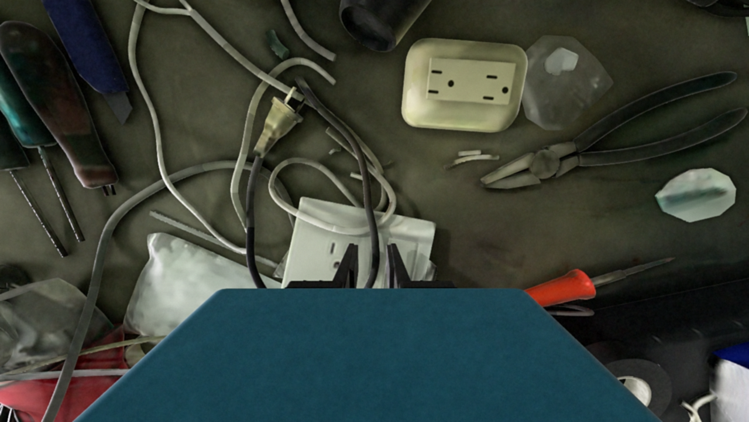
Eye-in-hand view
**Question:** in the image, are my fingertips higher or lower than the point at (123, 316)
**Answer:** Higher

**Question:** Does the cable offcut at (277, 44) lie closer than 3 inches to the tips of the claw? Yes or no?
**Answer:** No

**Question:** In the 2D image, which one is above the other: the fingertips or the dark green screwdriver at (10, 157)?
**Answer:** The dark green screwdriver at (10, 157)

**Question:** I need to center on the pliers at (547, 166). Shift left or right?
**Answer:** Right

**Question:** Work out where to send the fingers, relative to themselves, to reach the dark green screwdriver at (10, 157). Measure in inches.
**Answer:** 12.2 inches left; 2.9 inches up; 1.6 inches forward

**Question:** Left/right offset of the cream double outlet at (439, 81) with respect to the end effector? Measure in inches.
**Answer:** 2.0 inches right

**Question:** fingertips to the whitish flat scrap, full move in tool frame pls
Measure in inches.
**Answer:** 11.5 inches right; 1.8 inches up; 2.1 inches forward

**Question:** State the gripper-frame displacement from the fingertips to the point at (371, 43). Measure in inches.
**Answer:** 0.0 inches left; 6.3 inches up; 1.5 inches forward

